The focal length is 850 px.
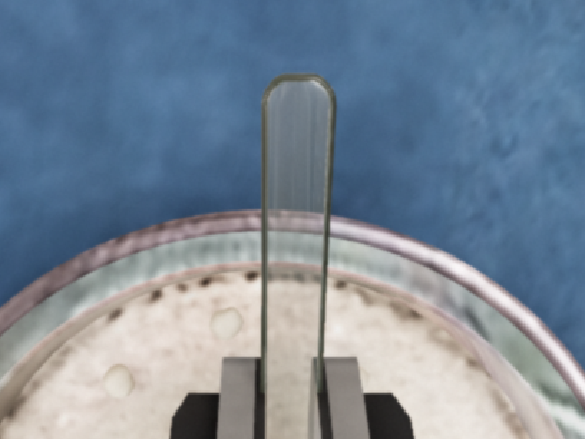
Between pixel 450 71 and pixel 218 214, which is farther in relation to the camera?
pixel 450 71

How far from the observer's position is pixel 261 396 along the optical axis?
0.395 feet

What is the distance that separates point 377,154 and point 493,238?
3.1 cm

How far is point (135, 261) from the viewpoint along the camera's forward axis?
14.1cm

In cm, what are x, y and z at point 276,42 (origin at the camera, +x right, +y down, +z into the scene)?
(-0.4, -3.7, 18.1)

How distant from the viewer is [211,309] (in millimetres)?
157

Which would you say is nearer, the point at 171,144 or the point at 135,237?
the point at 135,237

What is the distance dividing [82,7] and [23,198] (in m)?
0.042

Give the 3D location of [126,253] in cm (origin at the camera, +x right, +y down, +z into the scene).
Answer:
(-2.7, 0.6, 14.0)

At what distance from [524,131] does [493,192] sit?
1.4 centimetres

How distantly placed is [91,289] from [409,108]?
0.080 m

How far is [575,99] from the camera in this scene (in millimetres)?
184

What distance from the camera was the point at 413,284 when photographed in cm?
14.2

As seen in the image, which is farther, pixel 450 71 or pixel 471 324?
pixel 450 71

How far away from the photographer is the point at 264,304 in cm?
11.3

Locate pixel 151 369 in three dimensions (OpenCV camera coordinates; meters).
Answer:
(-0.027, 0.028, 0.159)

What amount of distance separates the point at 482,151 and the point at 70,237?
9.0cm

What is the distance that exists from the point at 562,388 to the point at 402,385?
0.098 ft

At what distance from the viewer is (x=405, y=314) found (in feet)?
0.513

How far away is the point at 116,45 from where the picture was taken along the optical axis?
7.10 inches

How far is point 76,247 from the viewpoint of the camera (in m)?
0.184
